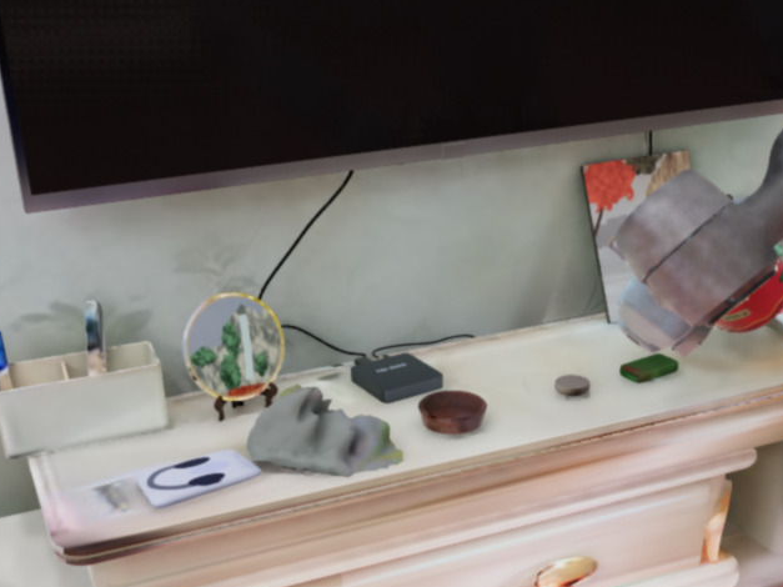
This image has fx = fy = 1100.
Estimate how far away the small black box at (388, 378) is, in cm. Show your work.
Actual span ~ 13.1 cm
Edge pixels: (352, 381), (443, 375)
Span in the image = sqrt((443 - 352)**2 + (381 - 375)**2) = 91 px
Distance = focal length * actual span / span in the image = 1100 * 13.1 / 91 = 158.4 cm
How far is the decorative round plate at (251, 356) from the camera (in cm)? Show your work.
Actual span ~ 14.5 cm
Edge pixels: (233, 292), (233, 400)
Span in the image = 400 - 292 = 108 px
Distance = focal length * actual span / span in the image = 1100 * 14.5 / 108 = 147.7 cm
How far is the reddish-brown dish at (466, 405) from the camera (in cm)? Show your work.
Actual span ~ 8.4 cm
Edge pixels: (419, 412), (485, 412)
Span in the image = 485 - 419 = 66 px
Distance = focal length * actual span / span in the image = 1100 * 8.4 / 66 = 140.0 cm
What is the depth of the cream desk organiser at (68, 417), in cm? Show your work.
Actual span ~ 13.0 cm
Edge pixels: (71, 353), (87, 444)
Span in the image = sqrt((87 - 71)**2 + (444 - 353)**2) = 92 px
Distance = focal length * actual span / span in the image = 1100 * 13.0 / 92 = 155.4 cm
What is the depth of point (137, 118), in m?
1.36
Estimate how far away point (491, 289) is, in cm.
176.0
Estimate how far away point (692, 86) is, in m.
1.62
